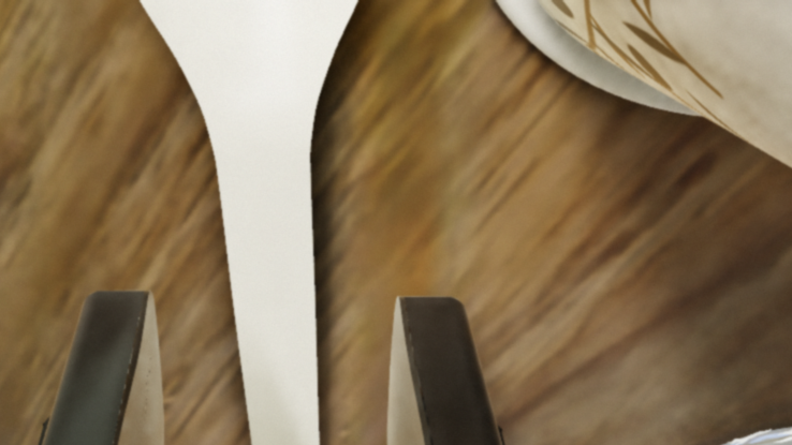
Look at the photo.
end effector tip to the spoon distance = 40 millimeters
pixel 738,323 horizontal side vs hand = right
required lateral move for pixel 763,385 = right
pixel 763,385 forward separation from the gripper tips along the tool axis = 43 millimeters
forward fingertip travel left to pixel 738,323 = 43 millimeters
